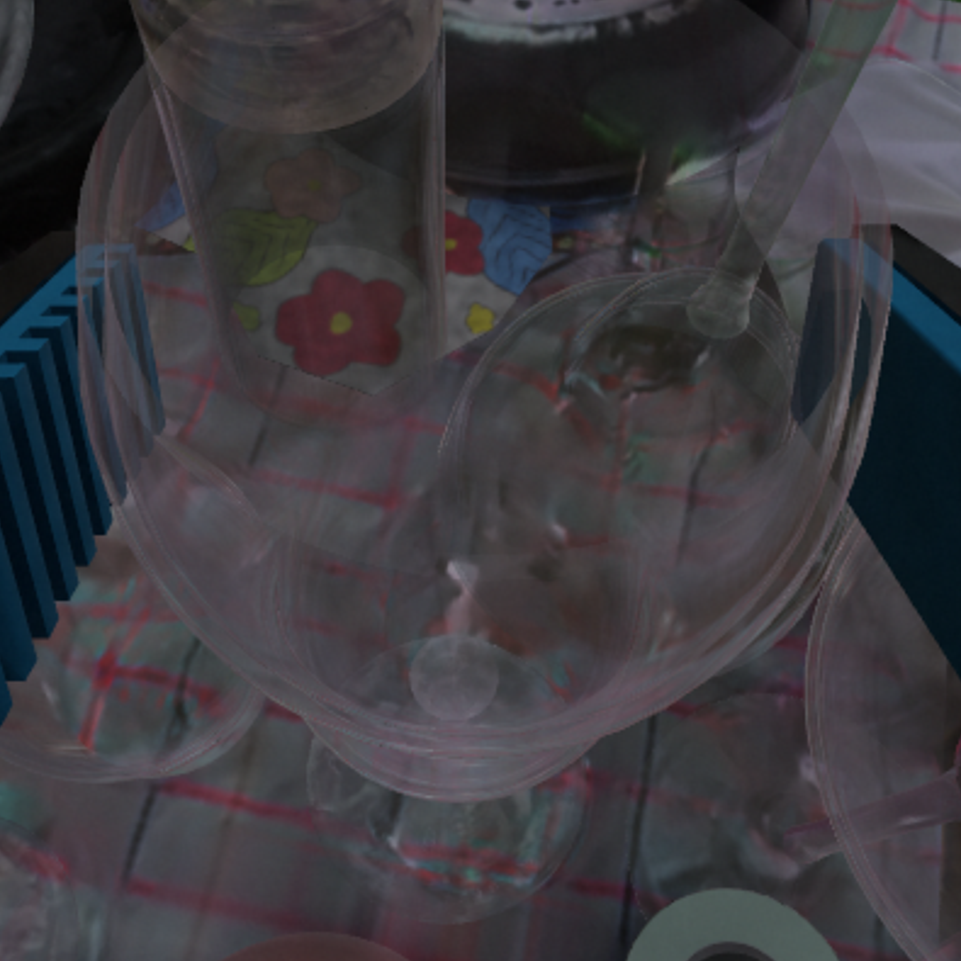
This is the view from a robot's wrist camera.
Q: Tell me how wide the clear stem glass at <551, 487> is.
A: 5.2 centimeters
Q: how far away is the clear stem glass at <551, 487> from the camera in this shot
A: 14.2 centimeters
